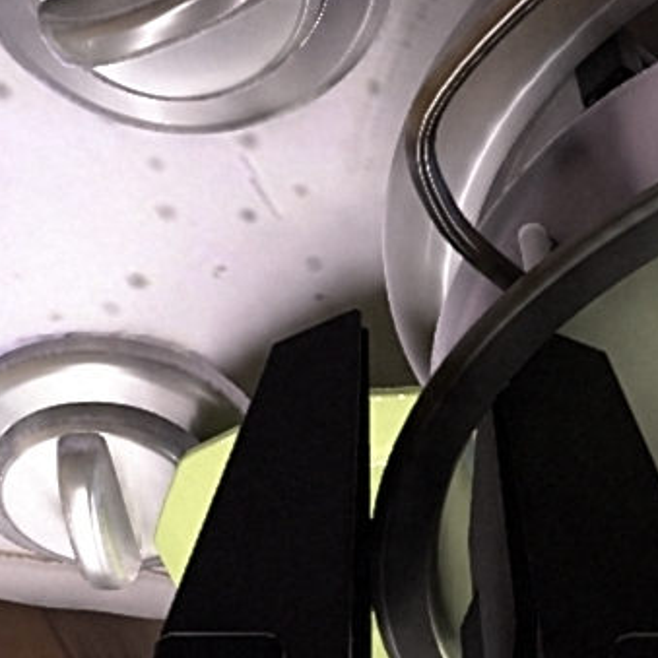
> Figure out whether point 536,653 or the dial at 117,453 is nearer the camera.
point 536,653
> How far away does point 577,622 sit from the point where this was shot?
8.9 cm
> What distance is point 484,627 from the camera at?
11.3 cm
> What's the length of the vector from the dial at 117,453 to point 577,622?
12.2 cm
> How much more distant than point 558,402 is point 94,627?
14.0 cm
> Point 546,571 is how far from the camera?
9.2 cm
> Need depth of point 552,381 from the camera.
10.6 cm
